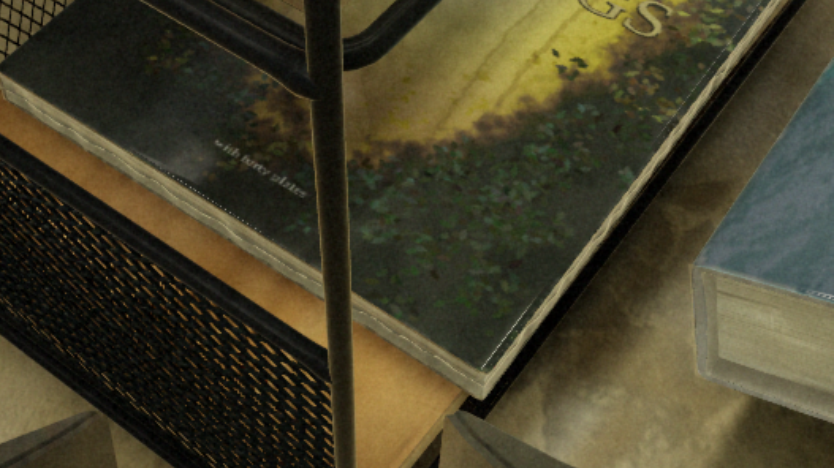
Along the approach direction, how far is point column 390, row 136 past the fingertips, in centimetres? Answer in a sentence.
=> The axial distance from the jaws to point column 390, row 136 is 14.3 centimetres.
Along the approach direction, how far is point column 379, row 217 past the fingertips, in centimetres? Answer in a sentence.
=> The axial distance from the jaws to point column 379, row 217 is 11.9 centimetres.
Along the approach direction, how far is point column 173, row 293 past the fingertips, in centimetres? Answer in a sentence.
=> The axial distance from the jaws to point column 173, row 293 is 5.5 centimetres.
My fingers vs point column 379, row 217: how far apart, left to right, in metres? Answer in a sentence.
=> The TCP must translate sideways to align with point column 379, row 217, by 0.018 metres to the right.
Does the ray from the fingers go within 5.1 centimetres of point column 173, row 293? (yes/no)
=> yes
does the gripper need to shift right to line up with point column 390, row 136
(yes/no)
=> yes
